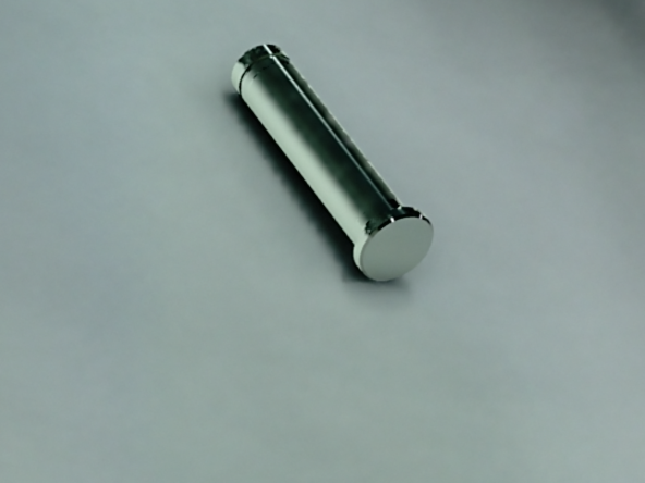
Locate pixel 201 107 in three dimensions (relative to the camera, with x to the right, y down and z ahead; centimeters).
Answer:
(-2.3, -2.6, 102.9)

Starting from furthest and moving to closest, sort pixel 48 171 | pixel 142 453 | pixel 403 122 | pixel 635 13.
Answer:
pixel 635 13, pixel 403 122, pixel 48 171, pixel 142 453

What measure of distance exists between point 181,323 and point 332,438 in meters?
0.04

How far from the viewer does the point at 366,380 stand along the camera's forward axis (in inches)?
38.34

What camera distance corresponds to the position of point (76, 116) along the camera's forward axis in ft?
3.30

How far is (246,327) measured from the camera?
97.1cm

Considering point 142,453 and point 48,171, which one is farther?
point 48,171

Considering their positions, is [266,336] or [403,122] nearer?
[266,336]

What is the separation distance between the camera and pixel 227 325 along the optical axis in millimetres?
969

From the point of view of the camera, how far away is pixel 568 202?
1059 millimetres

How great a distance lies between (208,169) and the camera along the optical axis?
1011 mm

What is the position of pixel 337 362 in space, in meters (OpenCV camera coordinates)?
(0.003, 0.022, 0.975)

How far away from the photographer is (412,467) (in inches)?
37.67

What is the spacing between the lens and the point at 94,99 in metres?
1.01

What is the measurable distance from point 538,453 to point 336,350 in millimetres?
42

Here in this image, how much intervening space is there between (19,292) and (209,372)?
0.122ft

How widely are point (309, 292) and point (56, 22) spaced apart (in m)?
0.08
